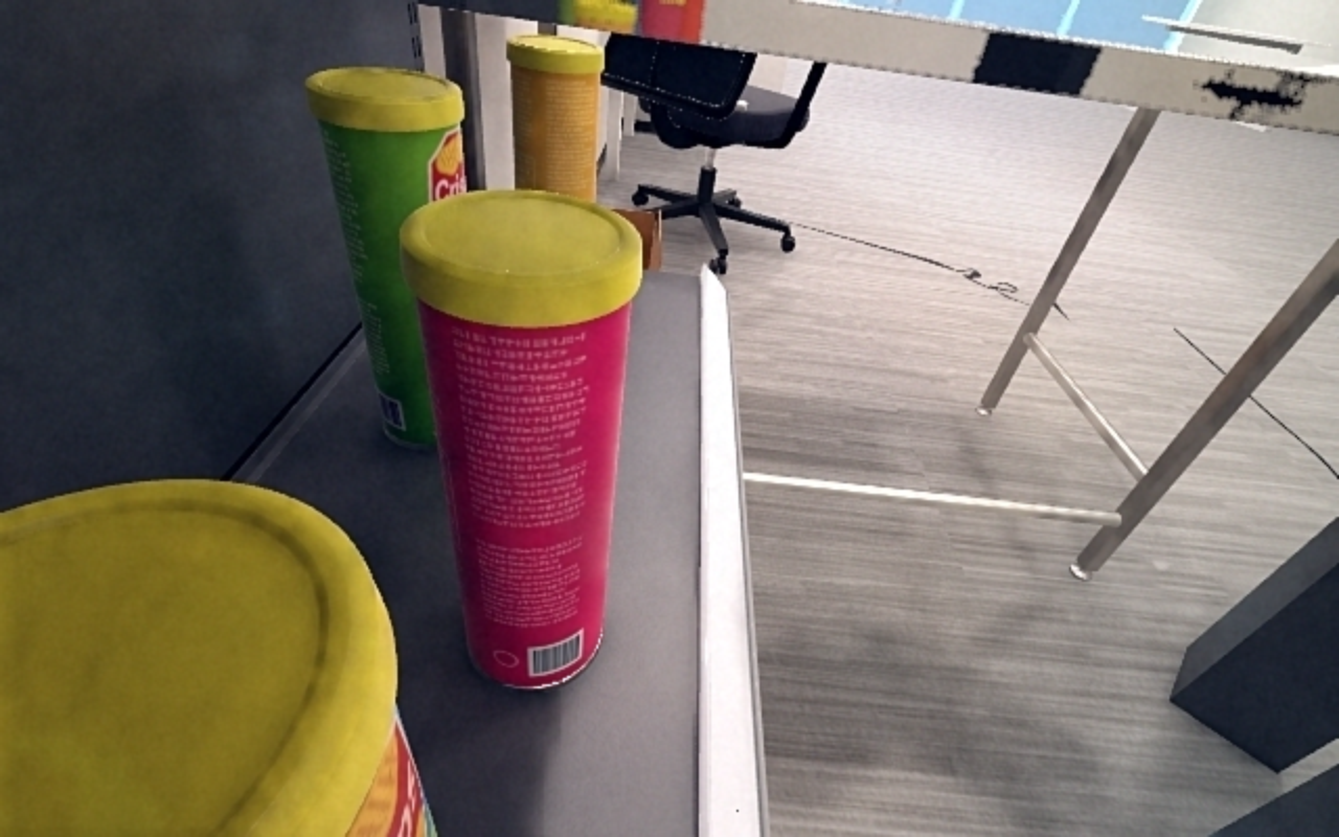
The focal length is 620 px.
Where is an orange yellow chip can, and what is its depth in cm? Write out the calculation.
Position in the image: (563, 139)
Edges: (512, 131), (598, 134)
Size in pixels = √((598 - 512)² + (134 - 131)²) = 86 px
True size ≈ 6.5 cm
Depth = focal length × true size / size in pixels = 620 × 6.5 / 86 = 46.9 cm
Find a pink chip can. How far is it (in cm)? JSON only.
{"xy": [524, 503], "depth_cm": 21.1}
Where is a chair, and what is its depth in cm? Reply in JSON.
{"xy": [718, 78], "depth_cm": 162.0}
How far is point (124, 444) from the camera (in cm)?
28.5
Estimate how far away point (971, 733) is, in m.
0.873
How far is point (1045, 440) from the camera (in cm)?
145.8
